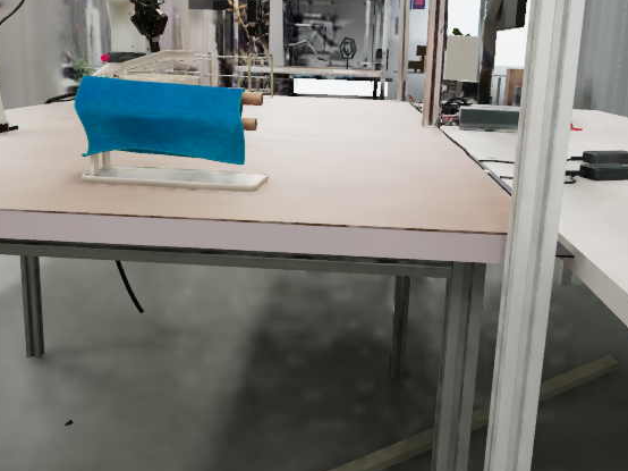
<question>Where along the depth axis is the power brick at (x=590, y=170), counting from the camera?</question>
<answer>~3.8 feet</answer>
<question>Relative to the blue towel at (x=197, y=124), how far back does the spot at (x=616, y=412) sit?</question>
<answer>~3.2 feet</answer>
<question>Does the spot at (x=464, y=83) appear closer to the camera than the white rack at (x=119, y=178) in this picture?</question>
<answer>no</answer>
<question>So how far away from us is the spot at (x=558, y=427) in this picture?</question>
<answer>~6.0 feet</answer>
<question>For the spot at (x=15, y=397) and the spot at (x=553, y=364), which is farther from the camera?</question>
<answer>the spot at (x=553, y=364)</answer>
